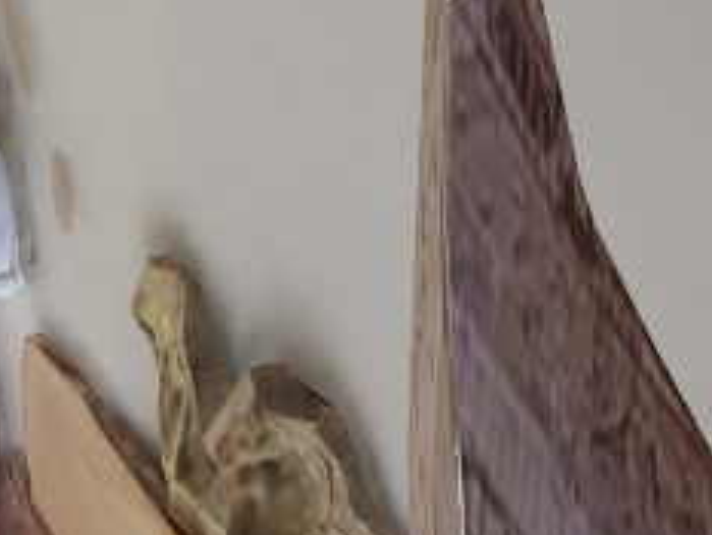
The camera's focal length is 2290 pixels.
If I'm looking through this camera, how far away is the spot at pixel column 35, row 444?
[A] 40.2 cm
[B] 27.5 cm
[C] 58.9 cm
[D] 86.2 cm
[C] 58.9 cm
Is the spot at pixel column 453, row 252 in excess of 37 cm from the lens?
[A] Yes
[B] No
[B] No
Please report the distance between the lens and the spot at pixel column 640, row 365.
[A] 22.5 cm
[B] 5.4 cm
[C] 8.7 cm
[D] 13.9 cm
[A] 22.5 cm
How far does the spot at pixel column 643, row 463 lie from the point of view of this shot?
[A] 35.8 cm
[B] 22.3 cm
[B] 22.3 cm
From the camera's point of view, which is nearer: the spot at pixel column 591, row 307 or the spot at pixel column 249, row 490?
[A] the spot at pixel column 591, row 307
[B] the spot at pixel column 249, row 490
[A] the spot at pixel column 591, row 307
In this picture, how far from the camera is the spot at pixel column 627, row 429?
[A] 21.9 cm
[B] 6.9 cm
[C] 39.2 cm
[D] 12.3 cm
[A] 21.9 cm
